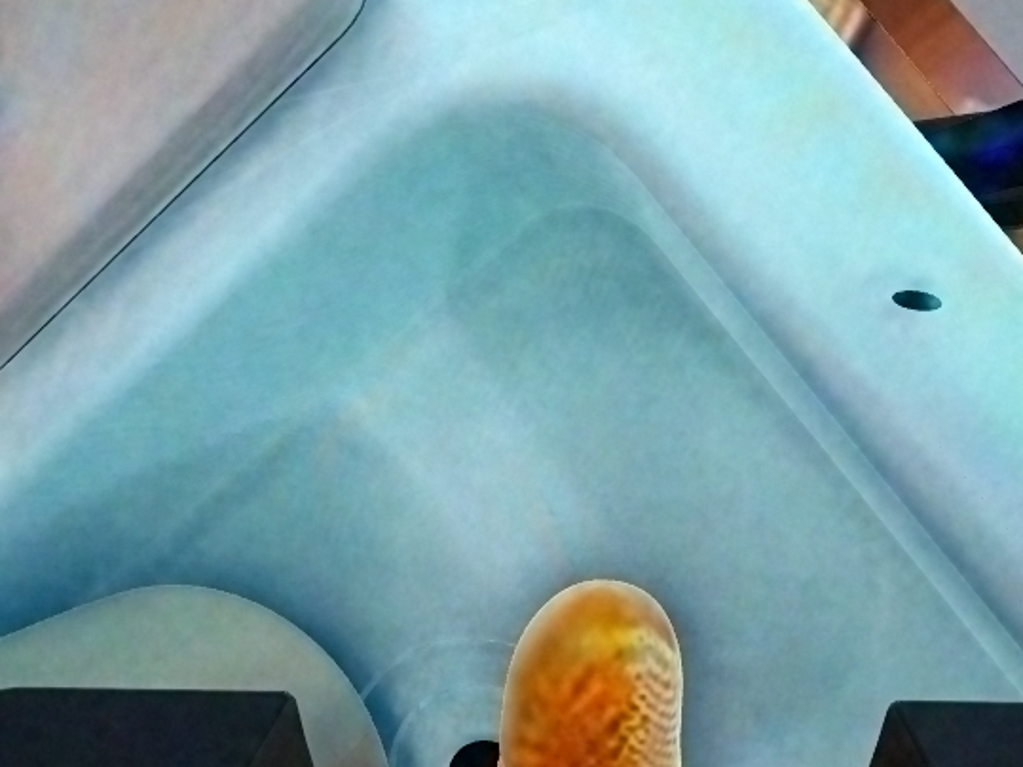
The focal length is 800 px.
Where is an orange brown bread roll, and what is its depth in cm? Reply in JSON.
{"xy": [574, 688], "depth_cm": 12.9}
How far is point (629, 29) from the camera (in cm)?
9.1
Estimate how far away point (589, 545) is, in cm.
15.4
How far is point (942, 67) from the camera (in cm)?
17.3
